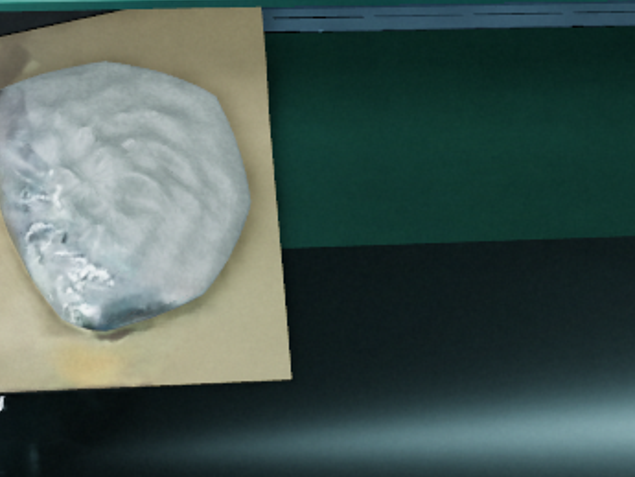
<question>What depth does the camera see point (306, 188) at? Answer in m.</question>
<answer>~2.54 m</answer>
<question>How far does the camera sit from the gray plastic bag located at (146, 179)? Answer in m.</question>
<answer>~2.42 m</answer>
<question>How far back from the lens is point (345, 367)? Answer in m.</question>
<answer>~2.46 m</answer>
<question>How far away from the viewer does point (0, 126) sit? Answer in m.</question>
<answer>~2.48 m</answer>
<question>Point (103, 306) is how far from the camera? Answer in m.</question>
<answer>~2.40 m</answer>
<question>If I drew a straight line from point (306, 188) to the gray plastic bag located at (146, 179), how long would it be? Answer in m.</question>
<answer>~0.21 m</answer>
